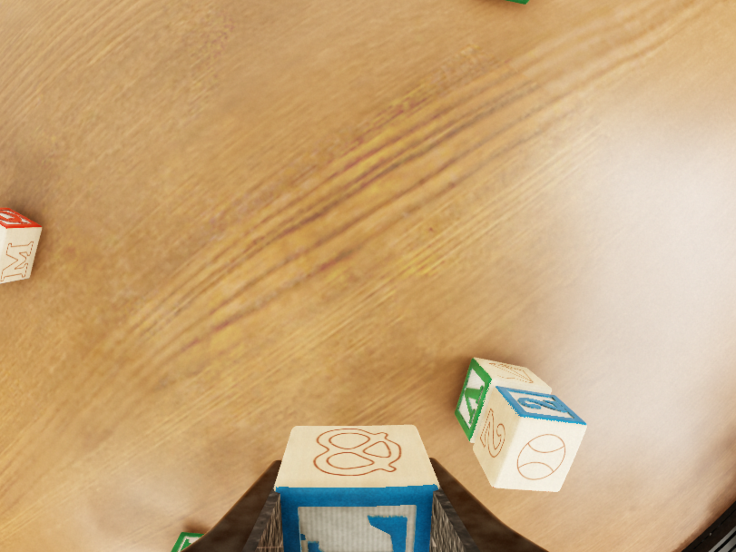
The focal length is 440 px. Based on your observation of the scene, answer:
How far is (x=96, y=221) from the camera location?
0.182 meters

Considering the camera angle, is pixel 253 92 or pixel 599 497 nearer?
pixel 253 92

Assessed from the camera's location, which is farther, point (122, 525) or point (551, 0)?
point (122, 525)

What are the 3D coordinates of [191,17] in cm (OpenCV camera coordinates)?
(-8.5, -12.6, 17.3)

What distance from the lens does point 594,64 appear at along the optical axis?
0.603 ft

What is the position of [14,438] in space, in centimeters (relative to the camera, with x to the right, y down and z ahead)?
(-21.7, 10.1, 19.3)

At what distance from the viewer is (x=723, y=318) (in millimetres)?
203

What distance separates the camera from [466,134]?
0.186 m

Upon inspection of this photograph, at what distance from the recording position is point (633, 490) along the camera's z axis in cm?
21.3

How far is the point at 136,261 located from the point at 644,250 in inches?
10.01

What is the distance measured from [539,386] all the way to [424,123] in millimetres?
123

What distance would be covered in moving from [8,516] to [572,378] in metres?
0.377

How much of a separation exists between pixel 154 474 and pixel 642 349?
0.272 meters

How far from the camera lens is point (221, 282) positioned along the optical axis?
0.618ft

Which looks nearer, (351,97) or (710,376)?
(351,97)

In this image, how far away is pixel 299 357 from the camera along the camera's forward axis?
194 millimetres

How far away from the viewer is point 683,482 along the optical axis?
0.708 feet
